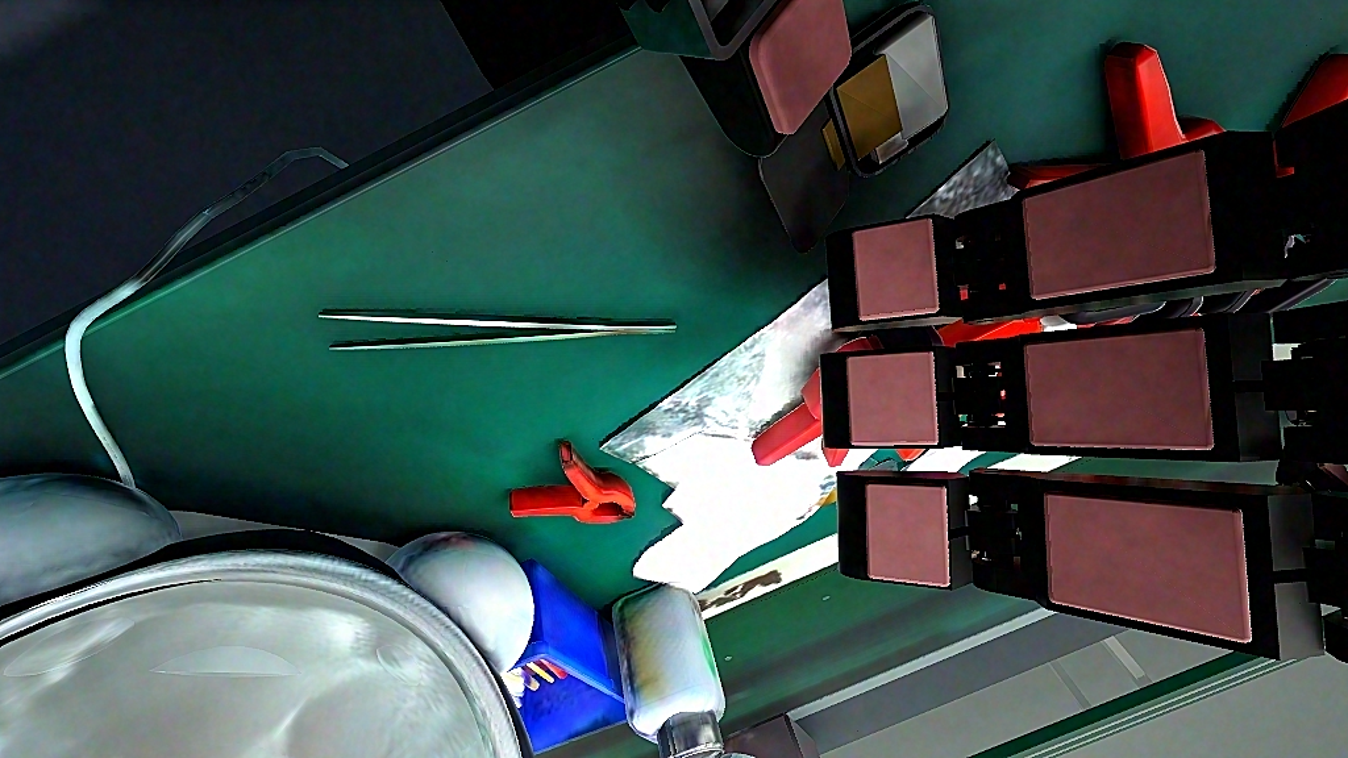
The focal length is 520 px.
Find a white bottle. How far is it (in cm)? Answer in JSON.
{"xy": [682, 679], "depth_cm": 28.7}
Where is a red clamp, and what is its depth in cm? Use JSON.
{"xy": [783, 437], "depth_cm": 23.9}
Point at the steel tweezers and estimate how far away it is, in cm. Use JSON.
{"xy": [560, 330], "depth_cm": 18.6}
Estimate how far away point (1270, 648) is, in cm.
9.0
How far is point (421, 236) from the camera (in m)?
0.15
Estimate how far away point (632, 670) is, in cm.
29.8
